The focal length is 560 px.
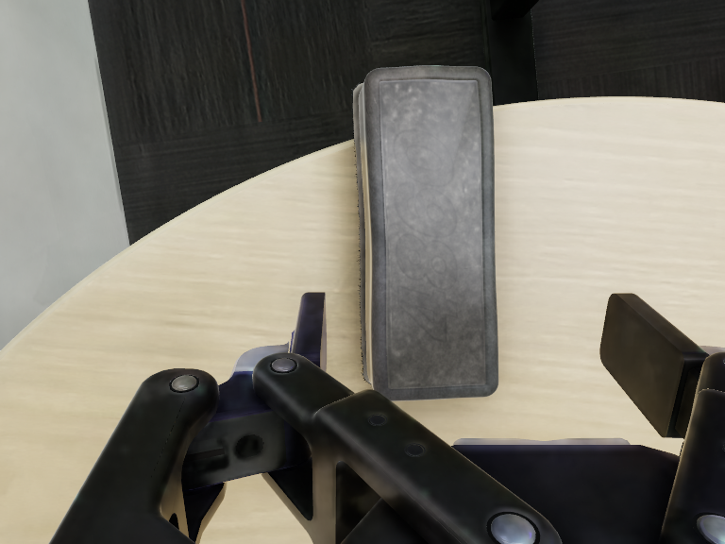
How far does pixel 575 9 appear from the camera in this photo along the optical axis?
0.91 metres

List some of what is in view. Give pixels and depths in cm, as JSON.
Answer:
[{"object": "dark grey eraser", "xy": [433, 191], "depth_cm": 20.7}]

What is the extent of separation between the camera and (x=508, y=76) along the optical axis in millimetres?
845

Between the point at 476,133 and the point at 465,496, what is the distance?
158mm

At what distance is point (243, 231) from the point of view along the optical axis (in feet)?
0.77

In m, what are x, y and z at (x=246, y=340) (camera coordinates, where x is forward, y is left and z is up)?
(0.239, 0.049, -0.029)

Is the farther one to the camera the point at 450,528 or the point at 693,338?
the point at 693,338

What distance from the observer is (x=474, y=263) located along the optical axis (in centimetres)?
21.0

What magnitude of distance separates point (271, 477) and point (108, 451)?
1.44 inches

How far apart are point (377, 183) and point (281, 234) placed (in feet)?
0.17

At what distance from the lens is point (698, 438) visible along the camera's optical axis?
8.5 cm

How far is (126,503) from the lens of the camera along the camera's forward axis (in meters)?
0.08

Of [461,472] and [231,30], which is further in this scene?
[231,30]

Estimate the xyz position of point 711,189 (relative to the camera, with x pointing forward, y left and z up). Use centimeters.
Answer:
(24.0, -14.9, 3.5)

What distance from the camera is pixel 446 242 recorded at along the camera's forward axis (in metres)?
0.21

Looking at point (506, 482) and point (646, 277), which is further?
point (646, 277)

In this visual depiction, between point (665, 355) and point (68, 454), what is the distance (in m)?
0.23

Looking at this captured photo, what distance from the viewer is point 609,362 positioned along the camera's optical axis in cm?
15.6
